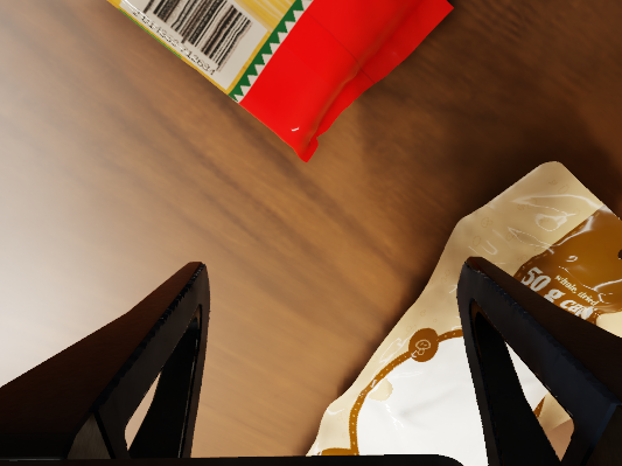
Question: Along the gripper's forward direction, how far do the fingertips have left to the point at <445, 241>? Round it. Reply in plain English.
Answer: 12 cm forward.

Question: How far ahead along the tool axis is the point at <542, 199> from the TCP? Round it. Reply in plain English.
Answer: 10 cm more.

Question: Give me the side offset to the point at <445, 241>, measured from the fingertips. Round it. Reply in plain English.
Answer: Close to 6 cm right.

